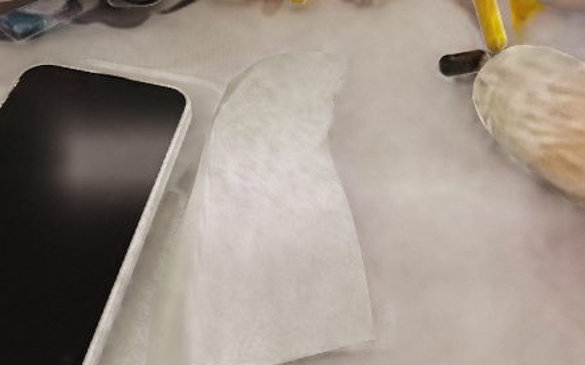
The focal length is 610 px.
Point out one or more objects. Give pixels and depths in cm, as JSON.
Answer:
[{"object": "tissue sheet", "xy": [248, 244], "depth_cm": 21.1}, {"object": "small blue lighter", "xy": [31, 15], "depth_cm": 27.6}]

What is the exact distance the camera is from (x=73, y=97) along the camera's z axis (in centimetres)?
24.7

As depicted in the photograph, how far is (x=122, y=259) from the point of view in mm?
203

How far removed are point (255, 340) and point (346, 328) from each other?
32 mm

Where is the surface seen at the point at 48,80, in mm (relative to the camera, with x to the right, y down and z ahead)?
(-100, -42, 252)

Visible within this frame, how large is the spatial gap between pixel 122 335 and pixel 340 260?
7.8 cm

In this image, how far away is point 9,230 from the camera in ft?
0.675

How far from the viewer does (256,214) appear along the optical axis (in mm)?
220

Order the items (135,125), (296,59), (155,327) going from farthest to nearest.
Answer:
(296,59) > (135,125) > (155,327)

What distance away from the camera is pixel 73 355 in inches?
7.15

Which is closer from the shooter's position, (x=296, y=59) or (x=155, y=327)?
(x=155, y=327)

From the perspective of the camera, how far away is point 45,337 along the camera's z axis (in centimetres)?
18.4

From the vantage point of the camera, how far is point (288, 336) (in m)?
0.202

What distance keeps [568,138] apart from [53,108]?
213 mm

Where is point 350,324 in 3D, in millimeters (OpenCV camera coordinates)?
(20, 48, 208)

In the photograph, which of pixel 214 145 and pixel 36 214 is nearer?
pixel 36 214

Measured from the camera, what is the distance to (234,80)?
27.6cm

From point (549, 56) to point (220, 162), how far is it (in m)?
0.168
